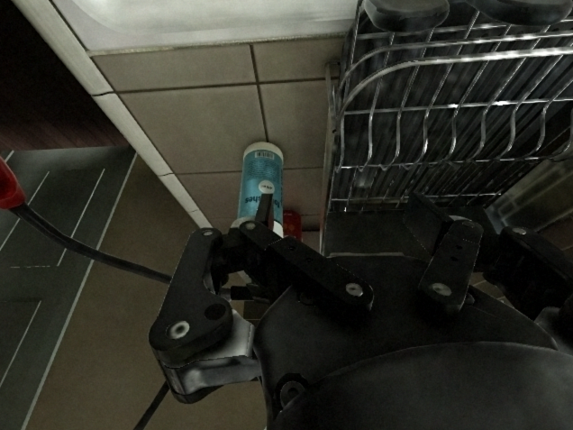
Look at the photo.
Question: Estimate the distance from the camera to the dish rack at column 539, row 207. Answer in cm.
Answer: 34.7

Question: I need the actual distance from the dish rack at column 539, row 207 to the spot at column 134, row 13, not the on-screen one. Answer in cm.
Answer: 55.4

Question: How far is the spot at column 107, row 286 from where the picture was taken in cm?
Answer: 111.7

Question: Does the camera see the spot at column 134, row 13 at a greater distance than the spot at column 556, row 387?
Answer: yes

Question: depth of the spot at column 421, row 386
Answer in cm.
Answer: 3.4

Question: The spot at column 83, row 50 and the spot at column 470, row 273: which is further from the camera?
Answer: spot at column 83, row 50

